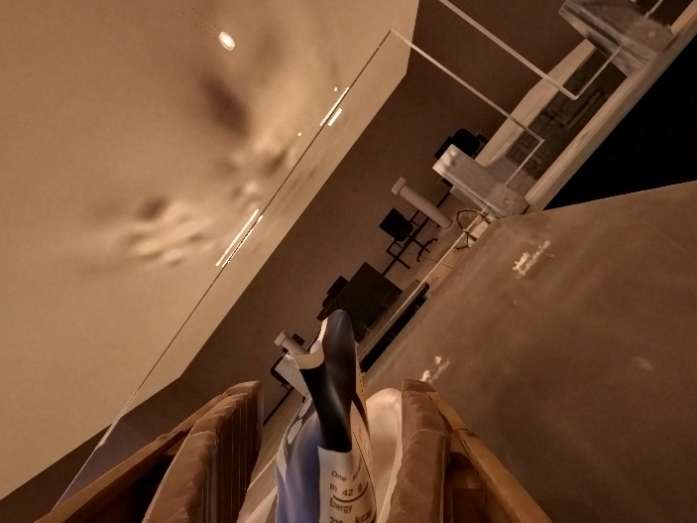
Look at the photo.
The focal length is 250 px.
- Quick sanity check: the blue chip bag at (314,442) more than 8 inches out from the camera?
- Nope
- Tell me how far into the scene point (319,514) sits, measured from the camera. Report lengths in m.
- Around 0.105 metres
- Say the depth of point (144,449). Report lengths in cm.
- Around 6.4 centimetres
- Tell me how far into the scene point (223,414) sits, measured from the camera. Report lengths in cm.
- Around 7.6 centimetres
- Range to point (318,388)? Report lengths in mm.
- Around 103 millimetres
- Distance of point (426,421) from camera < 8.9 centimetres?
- Yep
